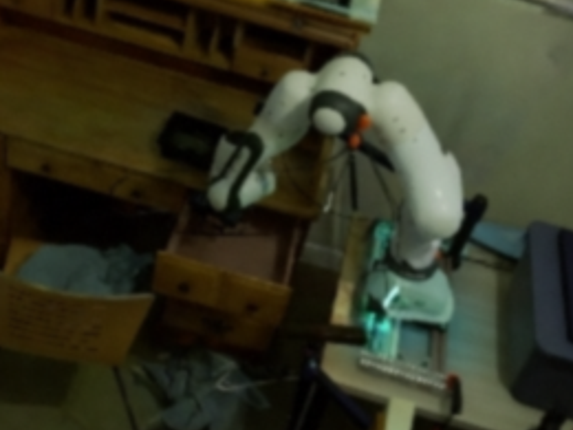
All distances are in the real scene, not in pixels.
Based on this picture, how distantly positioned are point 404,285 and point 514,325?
0.319 meters

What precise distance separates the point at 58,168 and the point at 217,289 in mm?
601

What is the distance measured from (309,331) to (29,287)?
2.142 feet

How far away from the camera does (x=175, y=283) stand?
6.800ft

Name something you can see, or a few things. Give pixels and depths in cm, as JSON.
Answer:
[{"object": "wooden chair", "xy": [93, 320], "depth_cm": 188.6}, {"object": "jeans", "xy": [203, 364], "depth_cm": 253.3}]

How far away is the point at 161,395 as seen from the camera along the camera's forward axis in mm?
2587

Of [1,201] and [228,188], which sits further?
[1,201]

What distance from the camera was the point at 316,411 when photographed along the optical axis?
84.86 inches

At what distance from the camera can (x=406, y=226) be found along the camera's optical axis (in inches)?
72.44

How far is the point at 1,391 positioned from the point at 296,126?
4.559 ft

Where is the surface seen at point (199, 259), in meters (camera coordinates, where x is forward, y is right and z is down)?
(2.208, -0.243, 0.122)

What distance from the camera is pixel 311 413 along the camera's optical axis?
7.105 ft

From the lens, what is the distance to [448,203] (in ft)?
5.526

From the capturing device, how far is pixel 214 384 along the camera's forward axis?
246.7 centimetres

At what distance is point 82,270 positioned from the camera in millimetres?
2199

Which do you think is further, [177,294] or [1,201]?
[1,201]

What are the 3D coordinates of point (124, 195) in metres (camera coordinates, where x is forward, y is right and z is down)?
(2.273, -0.467, -0.058)

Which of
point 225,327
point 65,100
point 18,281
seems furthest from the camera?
point 225,327
